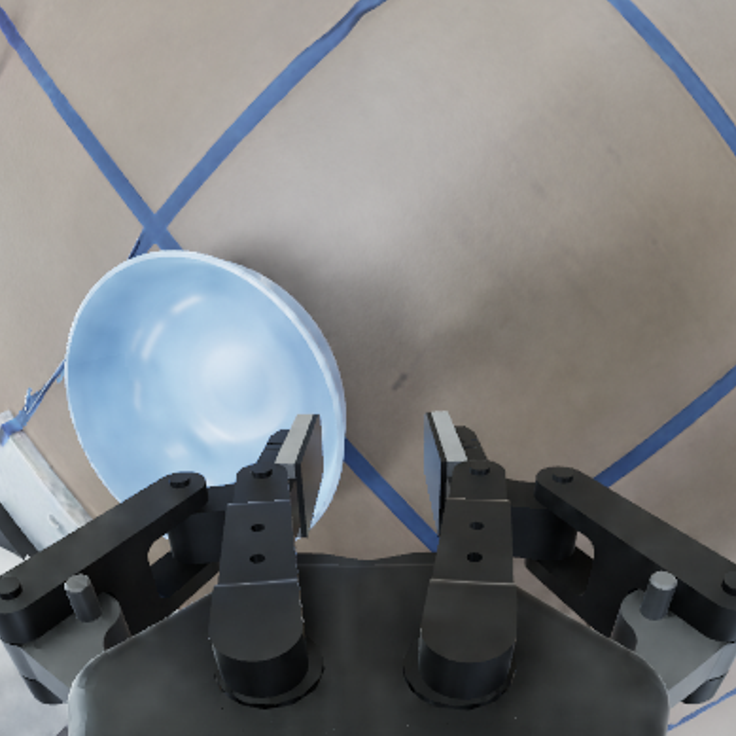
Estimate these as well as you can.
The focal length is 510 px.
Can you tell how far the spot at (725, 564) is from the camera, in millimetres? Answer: 68
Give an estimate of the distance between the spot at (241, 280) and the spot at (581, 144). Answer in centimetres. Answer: 15.8
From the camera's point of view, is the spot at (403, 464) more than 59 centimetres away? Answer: nope
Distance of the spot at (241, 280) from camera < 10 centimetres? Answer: nope
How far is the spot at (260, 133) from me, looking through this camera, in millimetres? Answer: 211
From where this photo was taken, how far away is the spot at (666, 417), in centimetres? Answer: 21.0
